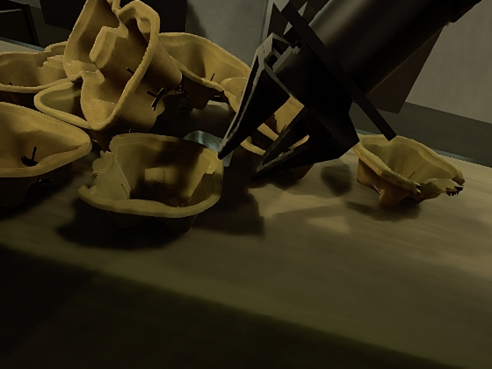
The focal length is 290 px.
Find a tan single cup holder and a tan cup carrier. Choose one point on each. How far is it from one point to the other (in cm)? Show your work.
Tan single cup holder: pixel (128, 166), depth ≈ 26.7 cm
Tan cup carrier: pixel (151, 72), depth ≈ 23.6 cm
Difference in the image plane ≈ 7.7 cm
Depth difference = 26.7 − 23.6 = 3.1 cm
Straight-line distance = √(difference in the image plane² + depth difference²) = √(7.7² + 3.1²) = 8.3 cm
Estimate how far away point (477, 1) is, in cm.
14.0
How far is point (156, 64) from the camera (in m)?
0.233
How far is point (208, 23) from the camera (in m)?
0.678
